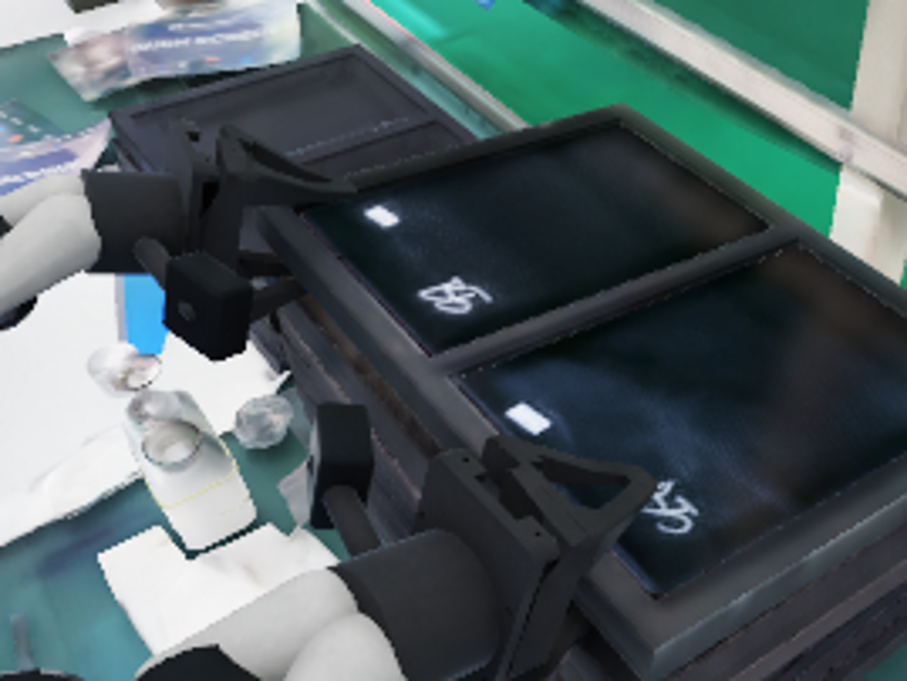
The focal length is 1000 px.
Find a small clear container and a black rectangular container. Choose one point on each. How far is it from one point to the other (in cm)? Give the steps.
Small clear container: at (116, 372), depth ≈ 72.3 cm
Black rectangular container: at (750, 578), depth ≈ 43.6 cm
Offset across the image ≈ 42.9 cm
Depth offset = 72.3 - 43.6 = 28.7 cm
Straight-line distance = sqrt(offset across the image^2 + depth offset^2) = sqrt(42.9^2 + 28.7^2) = 51.6 cm
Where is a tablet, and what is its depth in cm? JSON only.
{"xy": [473, 224], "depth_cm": 63.4}
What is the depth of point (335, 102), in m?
1.123
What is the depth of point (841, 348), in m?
0.570
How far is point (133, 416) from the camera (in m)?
0.723
